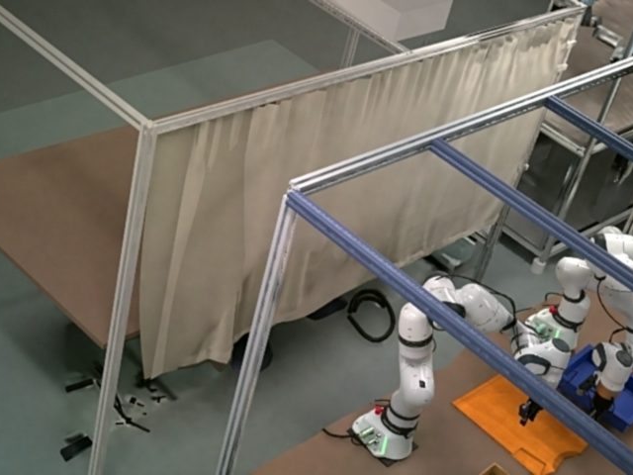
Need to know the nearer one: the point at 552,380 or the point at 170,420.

the point at 552,380

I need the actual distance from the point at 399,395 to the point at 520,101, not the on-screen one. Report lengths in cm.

105 cm

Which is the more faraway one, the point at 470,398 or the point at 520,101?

the point at 470,398

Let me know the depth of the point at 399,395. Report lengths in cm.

391 cm

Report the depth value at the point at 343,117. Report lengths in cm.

429 cm

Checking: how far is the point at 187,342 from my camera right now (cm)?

439 cm

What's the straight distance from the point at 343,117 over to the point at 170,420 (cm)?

159 cm

